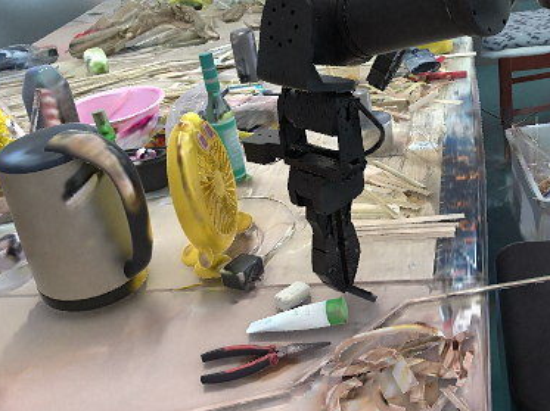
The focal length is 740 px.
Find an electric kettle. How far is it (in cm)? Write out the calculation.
Pixel: (103, 217)
Endpoints: (50, 126), (112, 303)
Apparent size = √((112 - 50)² + (303 - 126)²) = 188 px
Physical size ≈ 26.2 cm
Depth = focal length × physical size / apparent size = 740 × 26.2 / 188 = 103.1 cm
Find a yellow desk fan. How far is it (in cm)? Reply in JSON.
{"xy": [192, 165], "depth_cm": 100.6}
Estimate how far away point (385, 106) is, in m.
1.567
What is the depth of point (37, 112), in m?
1.171
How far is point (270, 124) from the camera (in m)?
1.538
